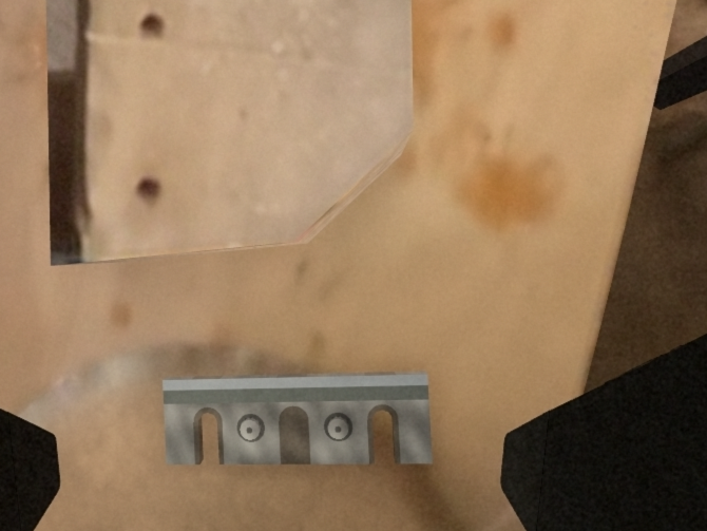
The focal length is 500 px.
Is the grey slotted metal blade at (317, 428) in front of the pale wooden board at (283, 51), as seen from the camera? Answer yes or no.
no
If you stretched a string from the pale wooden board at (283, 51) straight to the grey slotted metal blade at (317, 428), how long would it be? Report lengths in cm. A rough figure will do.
About 11 cm apart.
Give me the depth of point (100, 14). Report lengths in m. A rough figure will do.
It's about 0.12 m away.
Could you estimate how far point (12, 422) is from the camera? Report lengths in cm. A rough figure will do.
I'd say 8 cm.
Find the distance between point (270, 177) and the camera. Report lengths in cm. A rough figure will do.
The depth is 13 cm.
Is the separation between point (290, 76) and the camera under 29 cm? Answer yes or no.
yes
